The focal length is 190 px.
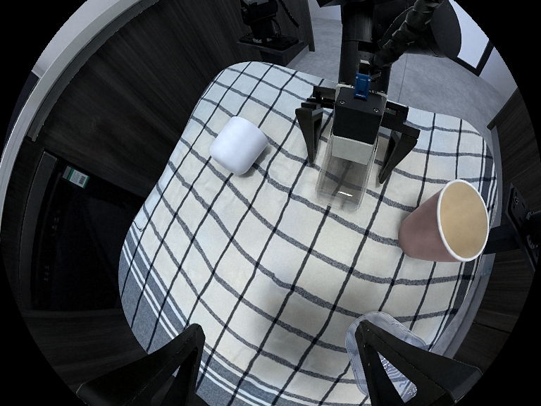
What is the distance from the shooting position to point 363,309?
0.193m

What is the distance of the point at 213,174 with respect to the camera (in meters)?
0.303

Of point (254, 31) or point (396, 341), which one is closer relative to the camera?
point (396, 341)

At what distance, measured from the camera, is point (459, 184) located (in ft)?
0.364

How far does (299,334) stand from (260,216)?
173mm

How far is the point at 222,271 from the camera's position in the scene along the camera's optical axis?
0.251 meters

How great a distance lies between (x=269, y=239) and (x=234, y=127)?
158 mm

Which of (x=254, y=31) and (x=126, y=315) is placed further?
(x=254, y=31)

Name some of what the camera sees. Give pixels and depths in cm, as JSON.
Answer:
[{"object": "white cup", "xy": [230, 146], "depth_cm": 23.2}, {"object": "pink cup", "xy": [429, 244], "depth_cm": 12.5}]

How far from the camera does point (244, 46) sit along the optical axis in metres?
0.429

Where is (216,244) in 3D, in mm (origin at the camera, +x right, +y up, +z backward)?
(-80, -62, -268)

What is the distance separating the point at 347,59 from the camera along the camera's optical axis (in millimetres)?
138

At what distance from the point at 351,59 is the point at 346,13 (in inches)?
2.23

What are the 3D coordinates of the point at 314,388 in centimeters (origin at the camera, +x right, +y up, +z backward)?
(6.2, -25.9, -16.8)

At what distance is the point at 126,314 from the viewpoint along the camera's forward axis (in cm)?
26.7

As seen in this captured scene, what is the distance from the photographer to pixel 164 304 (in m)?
0.255

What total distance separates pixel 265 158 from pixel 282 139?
0.043m

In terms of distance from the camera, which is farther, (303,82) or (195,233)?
(303,82)
